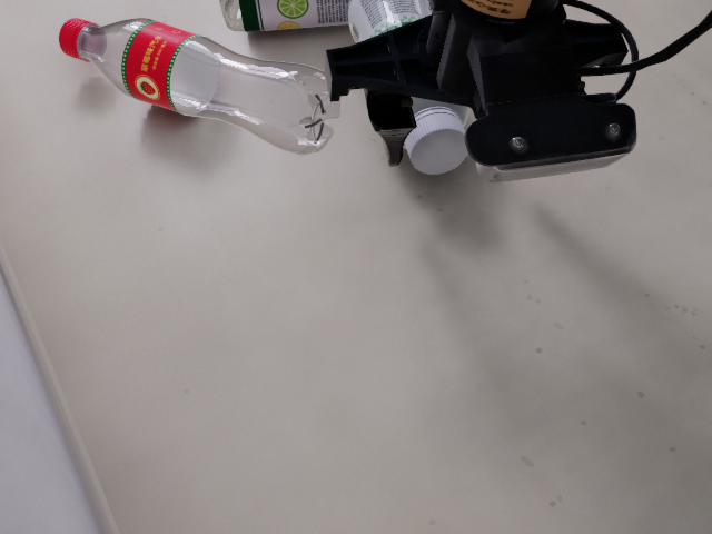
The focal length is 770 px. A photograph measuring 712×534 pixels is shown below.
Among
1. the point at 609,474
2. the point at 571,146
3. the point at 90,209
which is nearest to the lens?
the point at 571,146

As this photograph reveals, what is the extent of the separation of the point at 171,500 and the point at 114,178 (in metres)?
0.249

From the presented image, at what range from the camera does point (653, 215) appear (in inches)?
19.33

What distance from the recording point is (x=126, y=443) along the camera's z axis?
0.414 metres

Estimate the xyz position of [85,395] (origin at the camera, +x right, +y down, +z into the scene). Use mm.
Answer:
(-153, 72, 435)

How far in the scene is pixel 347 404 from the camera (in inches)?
16.55

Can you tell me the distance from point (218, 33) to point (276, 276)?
0.886ft

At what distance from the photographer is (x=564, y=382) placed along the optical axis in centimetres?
42.0

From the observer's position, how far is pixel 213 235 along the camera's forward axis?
19.87 inches

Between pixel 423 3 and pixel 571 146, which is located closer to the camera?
pixel 571 146

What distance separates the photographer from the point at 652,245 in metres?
0.476

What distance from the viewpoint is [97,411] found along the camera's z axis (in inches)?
16.85

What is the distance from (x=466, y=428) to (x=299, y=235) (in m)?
0.170

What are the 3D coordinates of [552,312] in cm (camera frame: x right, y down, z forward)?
(11.4, 2.6, 45.0)

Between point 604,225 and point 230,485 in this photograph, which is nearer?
point 230,485

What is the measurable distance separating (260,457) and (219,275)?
12.8 cm

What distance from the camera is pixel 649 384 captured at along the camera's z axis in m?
0.416
